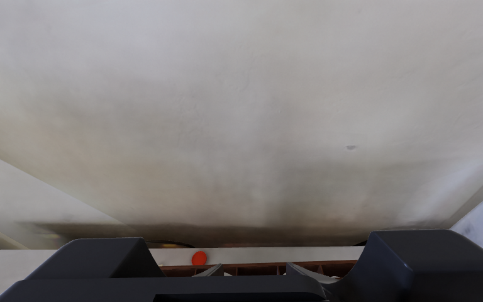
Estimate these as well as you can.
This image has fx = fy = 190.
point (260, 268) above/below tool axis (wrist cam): 0.016 m down
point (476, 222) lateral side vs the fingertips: right
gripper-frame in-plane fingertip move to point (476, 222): 0.380 m right; 0.085 m down
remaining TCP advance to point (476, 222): 0.162 m
